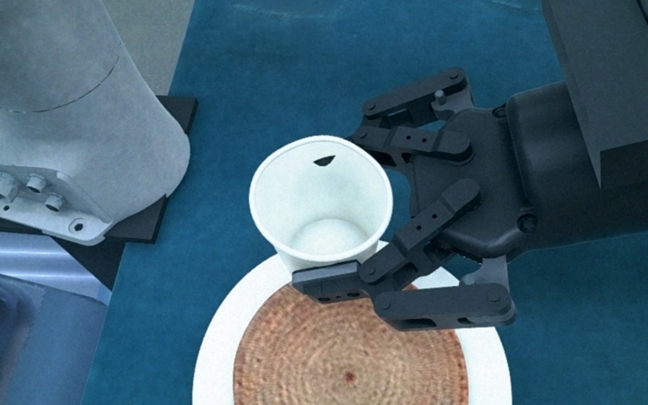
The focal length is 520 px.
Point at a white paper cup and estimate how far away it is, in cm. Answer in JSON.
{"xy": [283, 212], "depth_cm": 31.3}
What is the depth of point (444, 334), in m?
0.35
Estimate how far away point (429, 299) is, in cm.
22.8
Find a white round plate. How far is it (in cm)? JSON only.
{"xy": [231, 321], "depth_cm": 36.8}
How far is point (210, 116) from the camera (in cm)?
55.8
